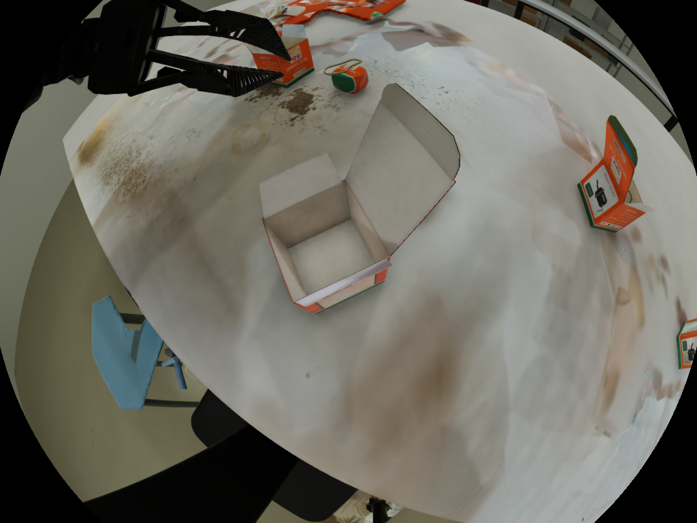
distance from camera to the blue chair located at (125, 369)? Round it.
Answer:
roughly 46 centimetres
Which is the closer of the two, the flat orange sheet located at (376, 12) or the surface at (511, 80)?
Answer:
the surface at (511, 80)
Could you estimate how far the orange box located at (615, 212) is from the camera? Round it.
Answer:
roughly 12 centimetres
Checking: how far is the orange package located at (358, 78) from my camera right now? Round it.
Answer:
roughly 20 centimetres
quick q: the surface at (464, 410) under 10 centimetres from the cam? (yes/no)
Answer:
no
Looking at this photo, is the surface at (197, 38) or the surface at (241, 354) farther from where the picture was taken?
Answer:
the surface at (197, 38)
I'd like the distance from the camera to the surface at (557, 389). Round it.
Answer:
roughly 12 centimetres
